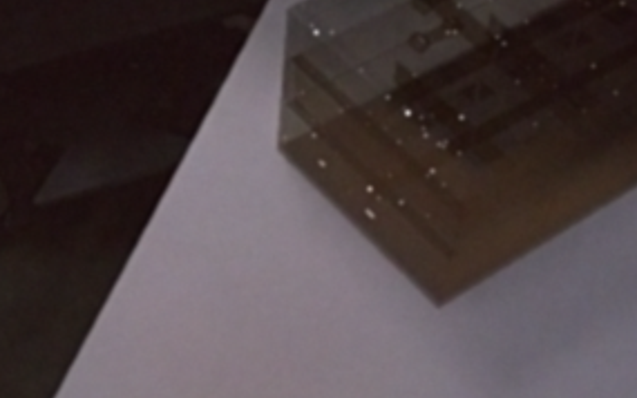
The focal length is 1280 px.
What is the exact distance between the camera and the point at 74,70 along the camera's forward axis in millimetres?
1351

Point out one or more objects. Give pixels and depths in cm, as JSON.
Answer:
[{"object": "transparent brown box", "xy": [486, 119], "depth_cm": 59.0}]

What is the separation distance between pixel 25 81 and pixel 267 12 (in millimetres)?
640

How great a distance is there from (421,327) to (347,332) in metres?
0.036

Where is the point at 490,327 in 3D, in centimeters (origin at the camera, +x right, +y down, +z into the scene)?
(8.4, 6.3, 64.0)

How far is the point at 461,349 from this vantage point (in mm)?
630

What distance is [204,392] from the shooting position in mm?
603

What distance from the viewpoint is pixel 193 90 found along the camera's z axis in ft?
4.421

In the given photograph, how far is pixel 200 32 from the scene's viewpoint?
1374 mm

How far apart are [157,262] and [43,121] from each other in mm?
708

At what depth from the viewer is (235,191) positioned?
686 millimetres

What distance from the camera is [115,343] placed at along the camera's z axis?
0.617 meters

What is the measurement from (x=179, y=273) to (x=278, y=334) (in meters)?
0.061

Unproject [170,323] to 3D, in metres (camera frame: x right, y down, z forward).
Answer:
(-0.072, 0.061, 0.627)

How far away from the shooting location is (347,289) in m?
0.649

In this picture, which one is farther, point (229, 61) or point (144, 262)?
point (229, 61)
